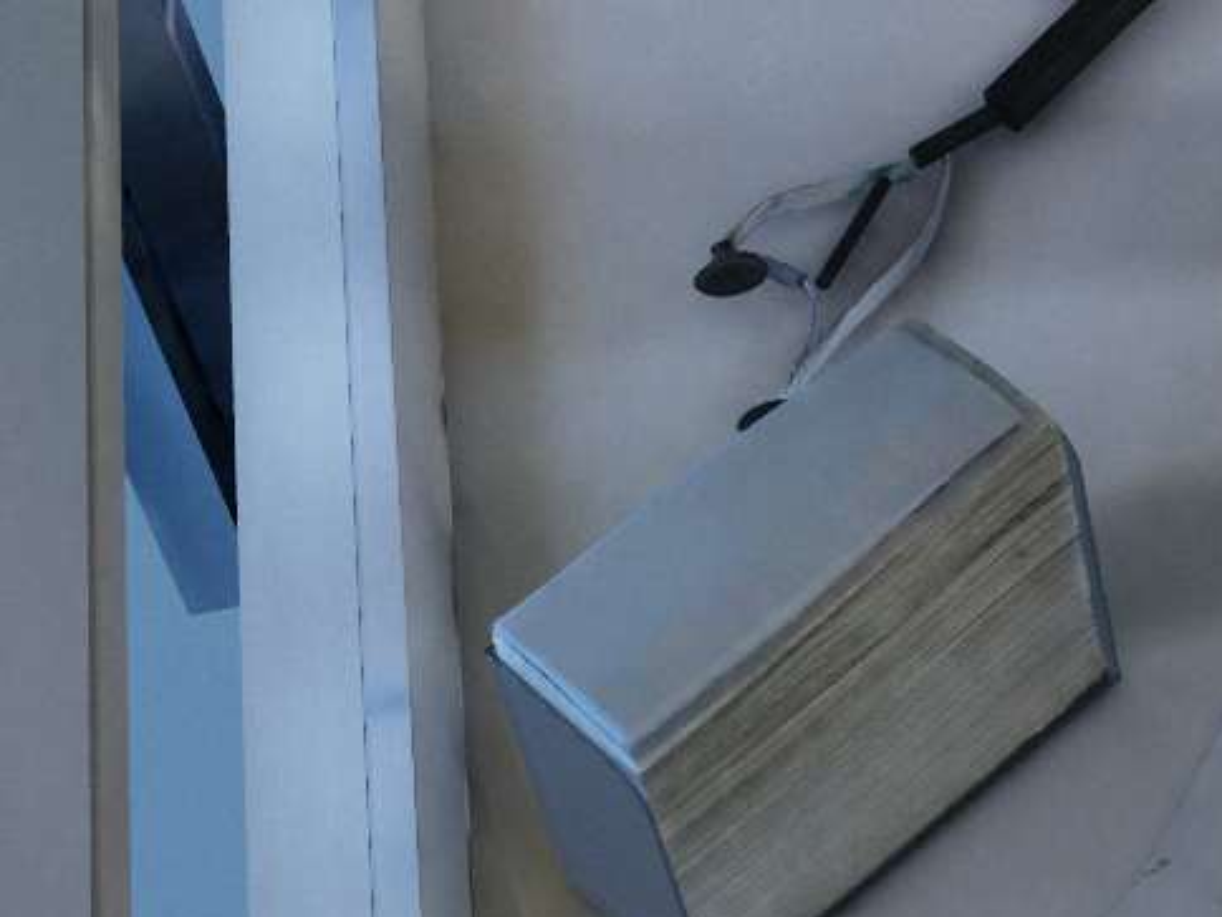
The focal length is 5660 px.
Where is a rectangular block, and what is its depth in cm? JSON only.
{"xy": [657, 572], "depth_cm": 221.5}
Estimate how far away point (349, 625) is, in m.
2.332
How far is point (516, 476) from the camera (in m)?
2.500
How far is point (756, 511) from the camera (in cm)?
222.2
